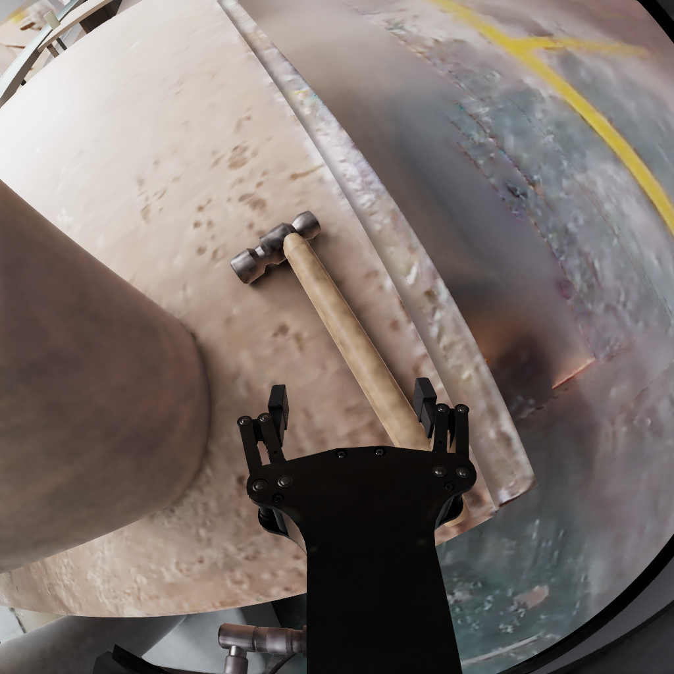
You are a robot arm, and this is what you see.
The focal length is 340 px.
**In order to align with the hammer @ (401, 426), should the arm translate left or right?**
right

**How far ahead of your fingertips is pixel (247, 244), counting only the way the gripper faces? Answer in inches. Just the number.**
8

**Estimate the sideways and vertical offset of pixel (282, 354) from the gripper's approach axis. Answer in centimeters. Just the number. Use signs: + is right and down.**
-5, 4

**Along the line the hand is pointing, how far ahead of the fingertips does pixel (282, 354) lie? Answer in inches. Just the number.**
4

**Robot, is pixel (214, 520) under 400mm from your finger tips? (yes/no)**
Yes.

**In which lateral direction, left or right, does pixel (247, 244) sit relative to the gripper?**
left

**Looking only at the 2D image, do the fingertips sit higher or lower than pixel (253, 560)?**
Higher.

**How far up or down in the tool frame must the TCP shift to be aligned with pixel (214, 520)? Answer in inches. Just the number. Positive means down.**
6

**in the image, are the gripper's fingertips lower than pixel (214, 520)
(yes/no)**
No.

